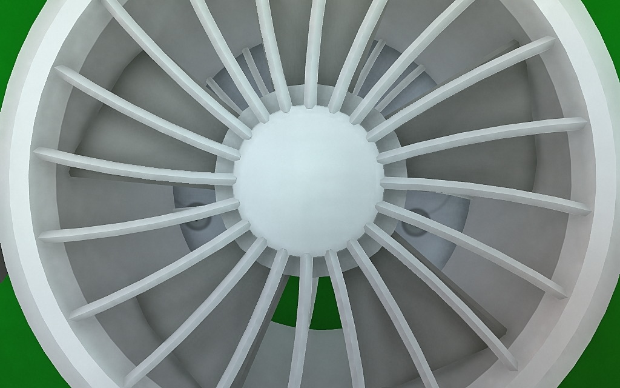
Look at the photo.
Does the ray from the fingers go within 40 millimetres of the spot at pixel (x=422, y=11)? yes
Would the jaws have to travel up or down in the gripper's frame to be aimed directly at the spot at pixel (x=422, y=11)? up
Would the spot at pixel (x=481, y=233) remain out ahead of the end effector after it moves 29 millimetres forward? no
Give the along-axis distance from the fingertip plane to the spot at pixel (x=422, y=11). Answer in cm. 1.4 centimetres
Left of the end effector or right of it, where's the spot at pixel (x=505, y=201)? right
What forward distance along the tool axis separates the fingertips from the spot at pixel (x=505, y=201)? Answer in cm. 0.8 centimetres
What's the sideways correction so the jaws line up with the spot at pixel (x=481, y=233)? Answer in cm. 2.2 centimetres to the right
